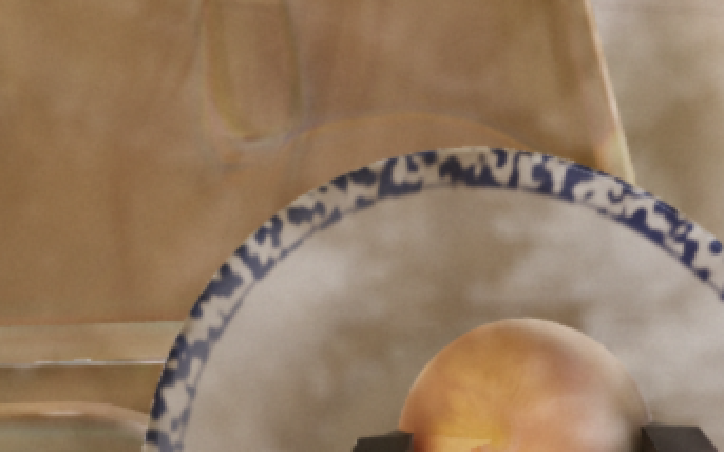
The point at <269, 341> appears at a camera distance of 25.5 cm.
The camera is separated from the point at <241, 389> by 24.7 cm.
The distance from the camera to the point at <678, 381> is 26.7 cm.
